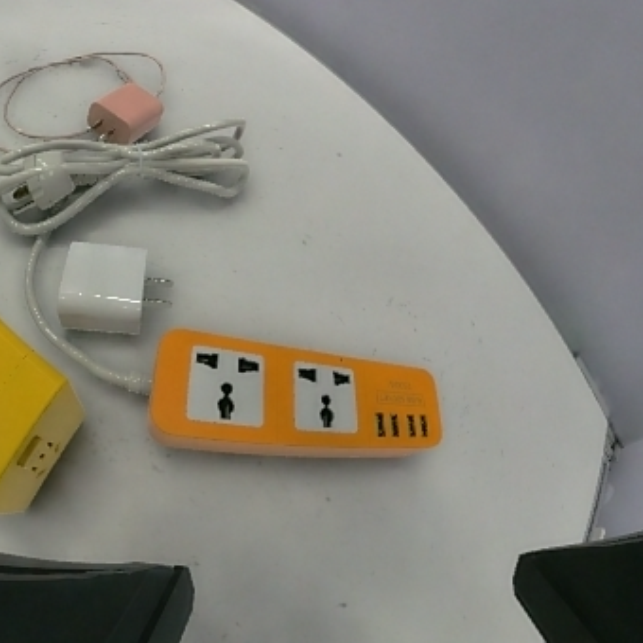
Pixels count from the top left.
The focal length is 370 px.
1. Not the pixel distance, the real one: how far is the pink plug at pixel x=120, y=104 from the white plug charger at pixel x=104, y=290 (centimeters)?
15.5 cm
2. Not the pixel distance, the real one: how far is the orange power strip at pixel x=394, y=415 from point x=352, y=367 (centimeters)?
3.6 cm
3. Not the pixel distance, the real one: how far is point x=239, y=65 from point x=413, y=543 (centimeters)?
49.4 cm
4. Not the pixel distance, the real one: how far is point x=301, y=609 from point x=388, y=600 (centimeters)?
5.7 cm
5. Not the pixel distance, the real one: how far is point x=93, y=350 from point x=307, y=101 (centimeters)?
36.0 cm
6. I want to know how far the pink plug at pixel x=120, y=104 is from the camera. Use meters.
0.203 m
